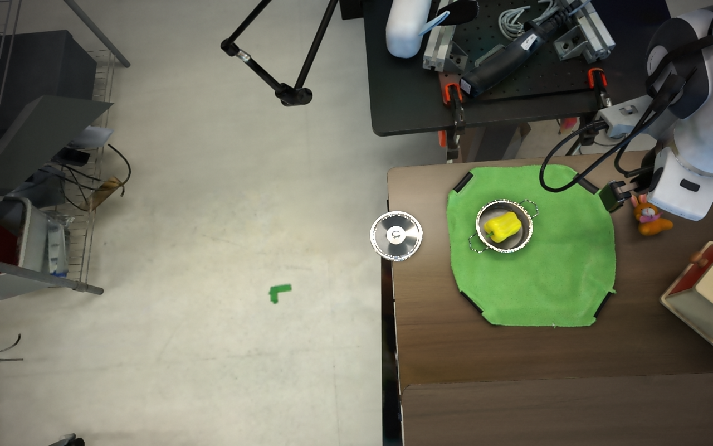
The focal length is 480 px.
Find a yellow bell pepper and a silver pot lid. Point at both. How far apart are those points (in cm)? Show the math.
Yellow bell pepper: pixel (503, 227), depth ≈ 84.9 cm
Silver pot lid: pixel (392, 240), depth ≈ 90.3 cm
Gap across the image ≈ 19.3 cm
Depth gap = 90.3 - 84.9 = 5.4 cm
Distance = √(gap across the image² + depth gap²) = √(19.3² + 5.4²) = 20.0 cm
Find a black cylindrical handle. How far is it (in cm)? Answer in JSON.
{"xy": [502, 56], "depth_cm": 88.6}
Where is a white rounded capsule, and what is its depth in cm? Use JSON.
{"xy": [411, 22], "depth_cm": 89.0}
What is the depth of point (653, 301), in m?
0.839
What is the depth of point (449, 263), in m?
0.886
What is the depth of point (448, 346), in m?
0.845
